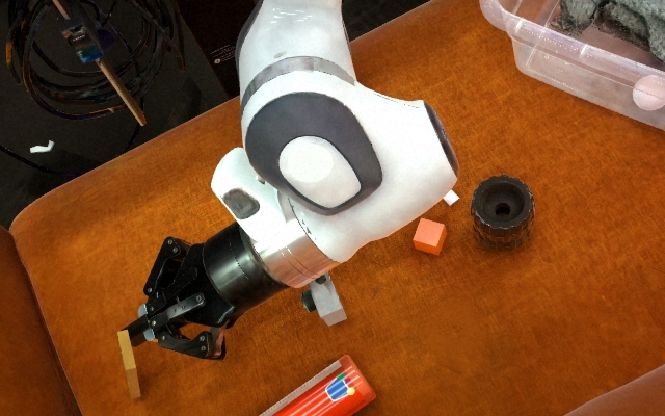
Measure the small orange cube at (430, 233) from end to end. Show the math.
Real size ≈ 3.3 cm
Edge pixels: (425, 251), (434, 221)
Apparent size = √((434 − 425)² + (251 − 221)²) = 31 px
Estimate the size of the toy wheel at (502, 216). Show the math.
Real size ≈ 6.5 cm
Edge pixels: (502, 174), (502, 242)
Apparent size = 242 − 174 = 68 px
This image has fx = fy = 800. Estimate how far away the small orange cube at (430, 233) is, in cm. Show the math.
Depth = focal length × real size ÷ apparent size = 800 × 3.3 ÷ 31 = 85.2 cm
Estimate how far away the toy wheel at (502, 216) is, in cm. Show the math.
Depth = focal length × real size ÷ apparent size = 800 × 6.5 ÷ 68 = 76.5 cm
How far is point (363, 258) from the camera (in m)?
0.826
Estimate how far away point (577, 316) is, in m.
0.761
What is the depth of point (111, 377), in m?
0.828
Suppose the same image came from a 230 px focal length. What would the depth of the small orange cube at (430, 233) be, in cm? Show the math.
Depth = focal length × real size ÷ apparent size = 230 × 3.3 ÷ 31 = 24.5 cm
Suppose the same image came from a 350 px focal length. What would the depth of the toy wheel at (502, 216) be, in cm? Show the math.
Depth = focal length × real size ÷ apparent size = 350 × 6.5 ÷ 68 = 33.5 cm
